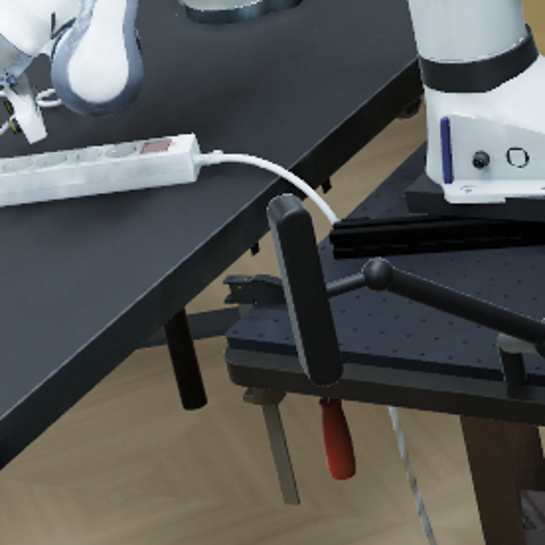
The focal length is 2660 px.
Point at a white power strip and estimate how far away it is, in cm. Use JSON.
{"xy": [174, 155], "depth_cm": 301.2}
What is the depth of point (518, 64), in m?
2.655
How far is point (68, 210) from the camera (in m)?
3.037
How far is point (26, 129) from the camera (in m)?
2.970
